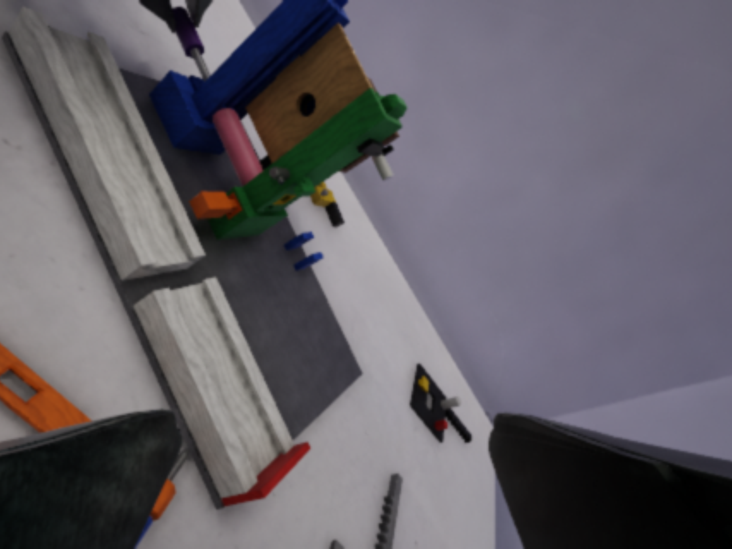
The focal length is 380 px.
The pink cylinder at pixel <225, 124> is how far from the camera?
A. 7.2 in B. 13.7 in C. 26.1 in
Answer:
B. 13.7 in
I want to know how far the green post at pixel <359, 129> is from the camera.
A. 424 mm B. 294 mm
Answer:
B. 294 mm
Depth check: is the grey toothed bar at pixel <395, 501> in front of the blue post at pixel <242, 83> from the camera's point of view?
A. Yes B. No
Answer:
B. No
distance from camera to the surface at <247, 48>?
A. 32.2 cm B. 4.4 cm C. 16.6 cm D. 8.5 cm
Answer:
A. 32.2 cm
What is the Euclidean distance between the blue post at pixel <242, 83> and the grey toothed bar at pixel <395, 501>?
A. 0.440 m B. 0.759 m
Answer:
A. 0.440 m
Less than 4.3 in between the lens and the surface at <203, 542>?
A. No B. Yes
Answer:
A. No
